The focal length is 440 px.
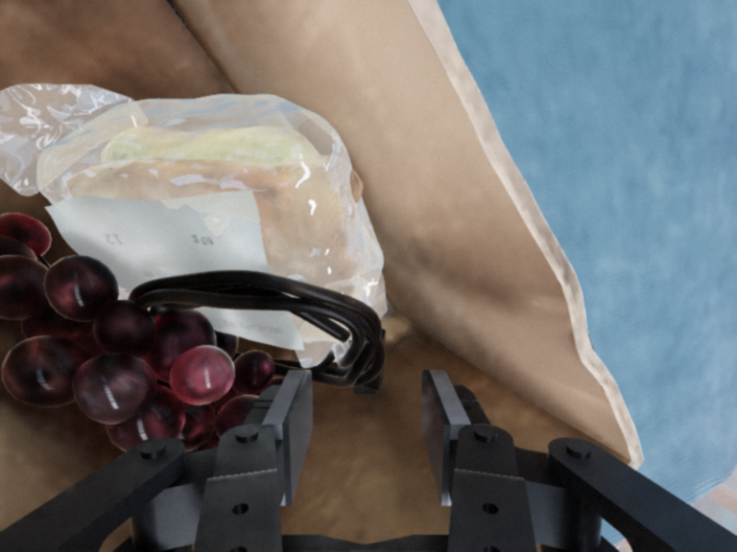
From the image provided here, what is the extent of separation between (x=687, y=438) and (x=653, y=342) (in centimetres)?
11.6

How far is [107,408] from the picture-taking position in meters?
0.122

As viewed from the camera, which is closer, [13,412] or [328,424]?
[13,412]

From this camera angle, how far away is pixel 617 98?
296 mm

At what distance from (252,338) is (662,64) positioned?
332 millimetres

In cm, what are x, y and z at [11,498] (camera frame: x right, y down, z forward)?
(-8.8, 5.5, 10.8)

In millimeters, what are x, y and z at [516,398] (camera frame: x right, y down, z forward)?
(52, 43, 155)

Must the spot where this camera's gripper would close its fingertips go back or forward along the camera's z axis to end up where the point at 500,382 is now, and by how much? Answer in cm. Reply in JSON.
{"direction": "forward", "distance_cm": 2.6}

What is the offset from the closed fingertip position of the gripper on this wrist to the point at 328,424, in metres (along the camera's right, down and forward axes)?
(-0.018, 0.027, 0.062)

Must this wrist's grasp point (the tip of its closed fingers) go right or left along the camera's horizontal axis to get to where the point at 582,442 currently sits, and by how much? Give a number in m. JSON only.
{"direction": "right", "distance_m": 0.046}

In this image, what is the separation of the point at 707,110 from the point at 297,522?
0.392 metres

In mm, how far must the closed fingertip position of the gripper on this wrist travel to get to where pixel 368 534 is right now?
44

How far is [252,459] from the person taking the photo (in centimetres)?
9.0

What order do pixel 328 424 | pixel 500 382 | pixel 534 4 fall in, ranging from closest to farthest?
1. pixel 500 382
2. pixel 328 424
3. pixel 534 4

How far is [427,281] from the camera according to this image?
0.152m

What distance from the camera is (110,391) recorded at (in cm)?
12.2

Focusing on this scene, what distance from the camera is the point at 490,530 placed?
0.212 feet

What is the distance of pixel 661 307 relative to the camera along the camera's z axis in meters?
0.351

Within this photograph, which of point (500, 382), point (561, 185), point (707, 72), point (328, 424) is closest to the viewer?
point (500, 382)

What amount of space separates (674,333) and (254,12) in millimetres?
392

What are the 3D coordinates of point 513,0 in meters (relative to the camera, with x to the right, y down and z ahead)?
(0.084, -0.159, 0.255)

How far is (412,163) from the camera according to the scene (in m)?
0.108

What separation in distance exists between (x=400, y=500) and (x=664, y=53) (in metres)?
0.339

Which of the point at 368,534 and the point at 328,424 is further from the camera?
the point at 328,424

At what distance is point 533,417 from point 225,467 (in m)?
0.101

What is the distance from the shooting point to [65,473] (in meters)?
0.130

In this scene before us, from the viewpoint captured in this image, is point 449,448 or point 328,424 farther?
point 328,424
